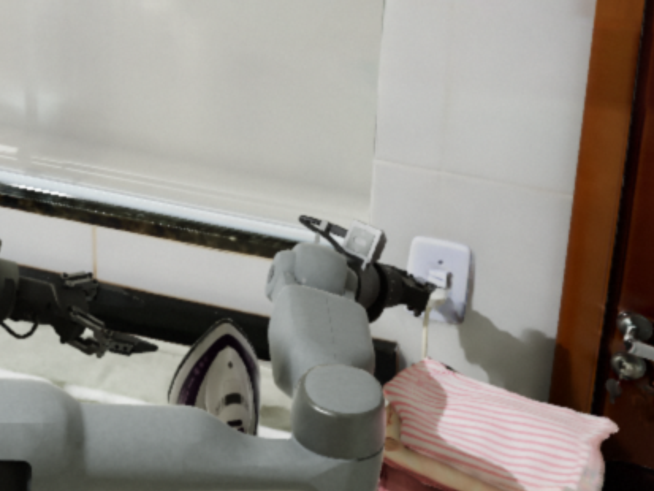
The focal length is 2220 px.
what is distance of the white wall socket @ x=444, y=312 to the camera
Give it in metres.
The camera is 2.84 meters from the white wall socket @ x=444, y=312.
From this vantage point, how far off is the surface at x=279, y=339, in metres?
Roughly 2.36 meters.
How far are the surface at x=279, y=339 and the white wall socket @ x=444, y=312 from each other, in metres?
roughly 0.52 meters
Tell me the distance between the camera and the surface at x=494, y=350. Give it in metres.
It's about 2.86 meters away.
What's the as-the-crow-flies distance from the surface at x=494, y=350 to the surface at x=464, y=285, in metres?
Roughly 0.11 meters in a straight line.
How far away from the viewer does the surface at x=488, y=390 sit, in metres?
That's 2.45 meters.
